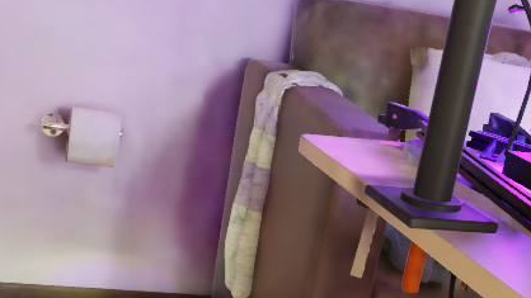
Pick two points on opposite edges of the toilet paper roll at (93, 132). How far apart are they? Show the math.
Physical span ≈ 11.6 cm
Endpoints: (90, 164), (96, 110)
Span in the image = √((96 − 90)² + (164 − 110)²) = 54 px
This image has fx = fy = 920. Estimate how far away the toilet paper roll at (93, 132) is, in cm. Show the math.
Distance from the camera = focal length × physical span ÷ span in the image = 920 × 11.6 ÷ 54 = 197.6 cm
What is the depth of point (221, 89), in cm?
209.5
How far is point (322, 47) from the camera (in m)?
1.943
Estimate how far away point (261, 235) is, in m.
1.790
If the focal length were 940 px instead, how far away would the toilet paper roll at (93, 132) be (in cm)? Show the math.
Distance from the camera = focal length × physical span ÷ span in the image = 940 × 11.6 ÷ 54 = 201.9 cm
